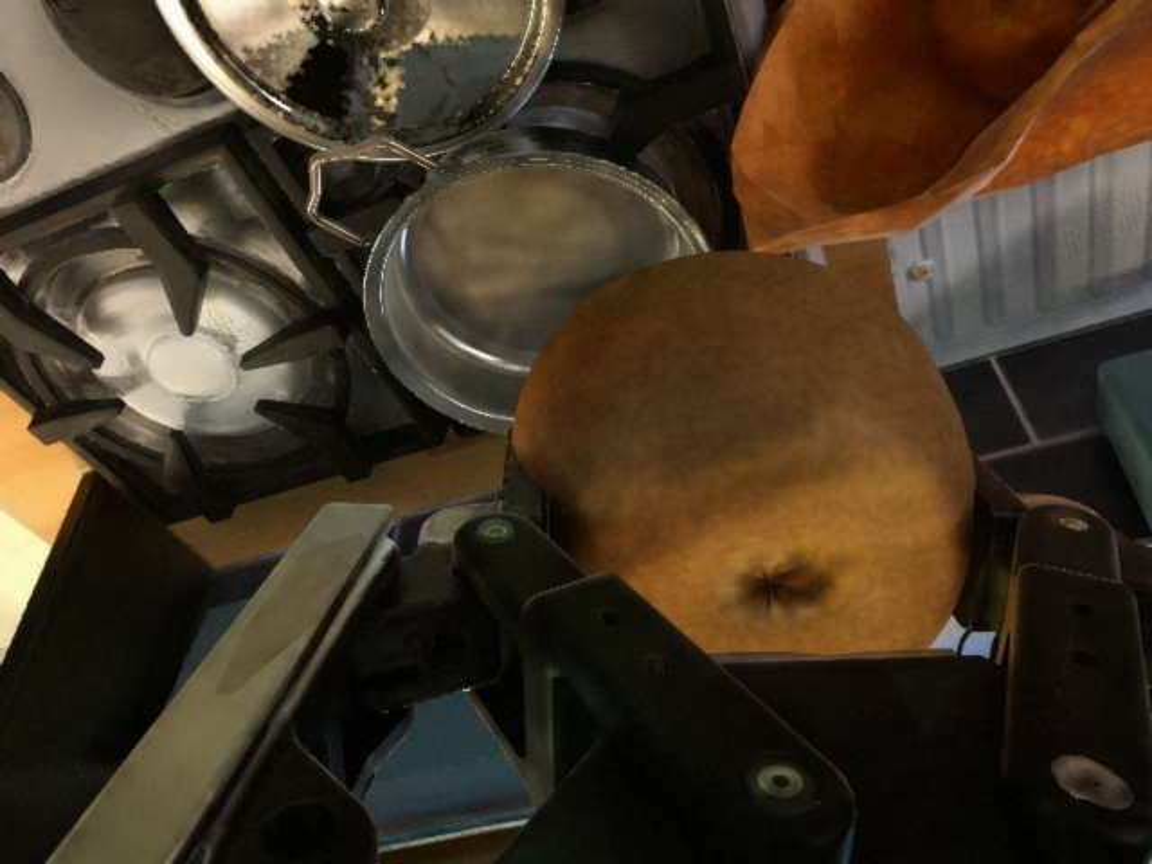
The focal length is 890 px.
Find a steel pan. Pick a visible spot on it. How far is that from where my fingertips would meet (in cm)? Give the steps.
Where the fingertips would meet: pixel (716, 450), depth ≈ 17.3 cm
Steel pan: pixel (486, 243), depth ≈ 26.8 cm
Forward = object depth − fingertip depth = 26.8 − 17.3 = 9.5 cm
Right of the fingertips ≈ -5.4 cm
Down from the fingertips ≈ -6.0 cm
Straight-line distance = √(forward² + right² + down²) = √(9.5² + (-5.4)² + (-6.0)²) = 12.5 cm
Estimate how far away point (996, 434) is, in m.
0.32
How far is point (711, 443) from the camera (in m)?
0.12
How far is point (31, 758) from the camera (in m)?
0.33
